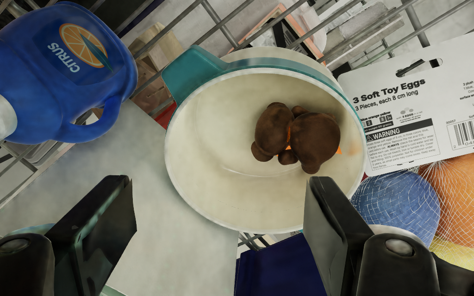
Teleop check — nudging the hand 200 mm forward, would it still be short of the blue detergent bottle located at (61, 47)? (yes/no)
no
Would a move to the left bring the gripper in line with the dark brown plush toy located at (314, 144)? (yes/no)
no
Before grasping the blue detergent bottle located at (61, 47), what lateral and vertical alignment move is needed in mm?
87 mm to the left; 50 mm up
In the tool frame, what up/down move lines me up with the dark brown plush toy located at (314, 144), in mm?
11 mm down
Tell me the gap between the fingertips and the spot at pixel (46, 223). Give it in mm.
98 mm
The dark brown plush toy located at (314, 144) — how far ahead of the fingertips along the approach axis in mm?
106 mm
